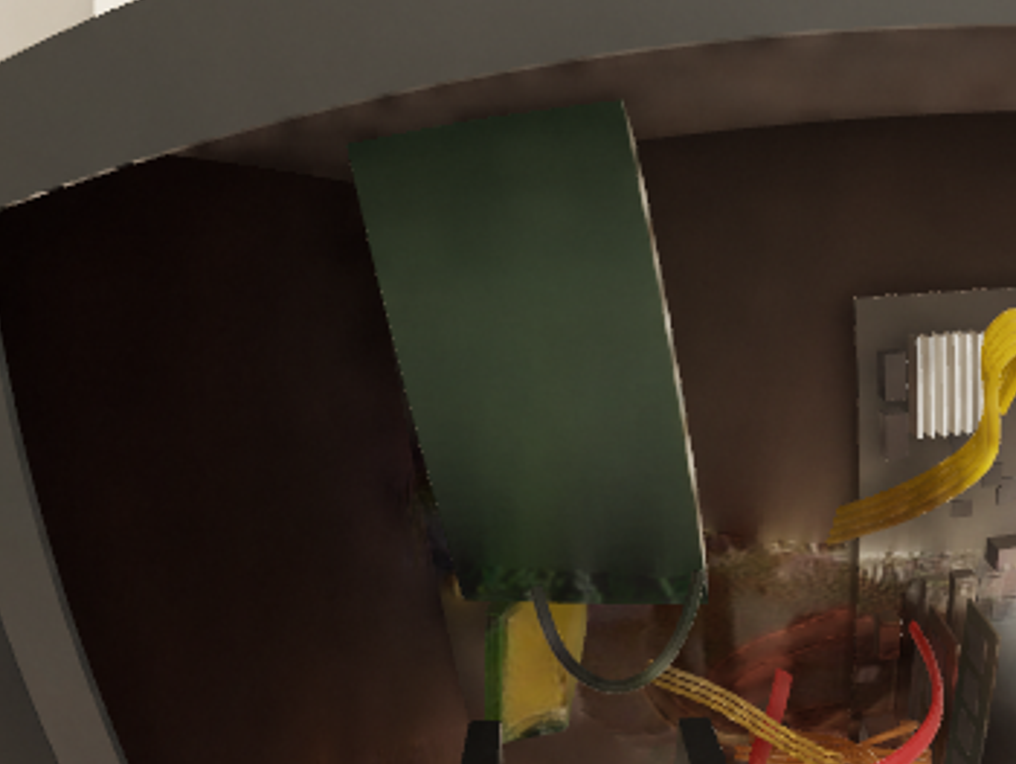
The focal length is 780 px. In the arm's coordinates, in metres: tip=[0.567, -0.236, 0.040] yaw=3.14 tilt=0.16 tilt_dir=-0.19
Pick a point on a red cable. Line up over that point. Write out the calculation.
Red cable: pixel (764, 748)
Where the gripper would land: (617, 591)
Offset right in the picture ≈ 0.051 m
Offset up in the picture ≈ -0.037 m
Picture right, in the arm's axes = (cos(yaw), sin(yaw)) = (cos(3.14), sin(3.14)) = (-1.000, 0.002)
Picture up, in the arm's axes = (-sin(yaw), cos(yaw)) = (-0.002, -1.000)
Move = offset right × picture right + offset up × picture up = 0.051 × (-1.000, 0.002) + (-0.037) × (-0.002, -1.000) = (-0.051, 0.037) m
Goal = tip + move = (0.567, -0.236) + (-0.051, 0.037) = (0.516, -0.199) m
Length of the move = √((-0.051)² + 0.037²) = 0.063 m
Lined up already (within 0.02 m)? 0.063 ≥ 0.02, so no
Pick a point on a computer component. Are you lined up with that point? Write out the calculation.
Computer component: pixel (976, 718)
Where the gripper would land: (617, 591)
Offset right in the picture ≈ 0.119 m
Offset up in the picture ≈ -0.025 m
Picture right, in the arm's axes = (cos(yaw), sin(yaw)) = (cos(3.14), sin(3.14)) = (-1.000, 0.002)
Picture up, in the arm's axes = (-sin(yaw), cos(yaw)) = (-0.002, -1.000)
Move = offset right × picture right + offset up × picture up = 0.119 × (-1.000, 0.002) + (-0.025) × (-0.002, -1.000) = (-0.119, 0.025) m
Goal = tip + move = (0.567, -0.236) + (-0.119, 0.025) = (0.448, -0.211) m
Length of the move = √((-0.119)² + 0.025²) = 0.122 m
Lined up (within 0.02 m)? 0.122 ≥ 0.02, so no
